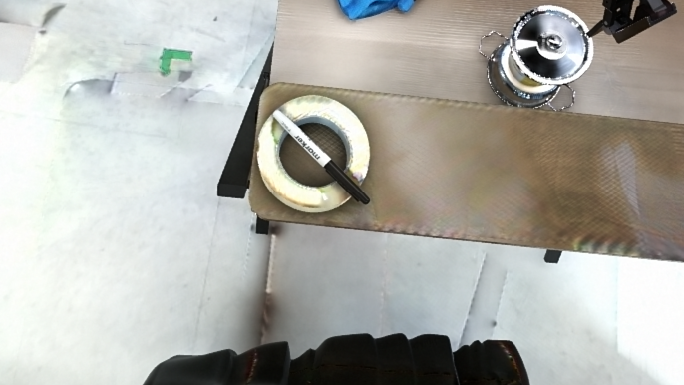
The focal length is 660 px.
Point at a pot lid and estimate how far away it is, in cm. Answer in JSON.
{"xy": [553, 57], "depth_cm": 76.1}
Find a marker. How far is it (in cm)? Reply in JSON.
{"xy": [314, 147], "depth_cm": 66.2}
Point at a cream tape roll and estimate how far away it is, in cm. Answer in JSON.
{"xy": [270, 149], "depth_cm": 67.2}
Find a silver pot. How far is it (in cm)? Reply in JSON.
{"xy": [519, 98], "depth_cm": 82.5}
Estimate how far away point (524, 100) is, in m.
0.83
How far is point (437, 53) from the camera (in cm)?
85.7
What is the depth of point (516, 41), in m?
0.77
